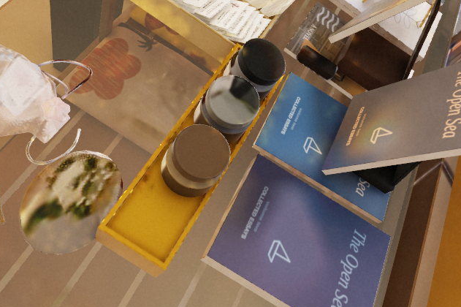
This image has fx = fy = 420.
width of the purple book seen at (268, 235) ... 8 inches
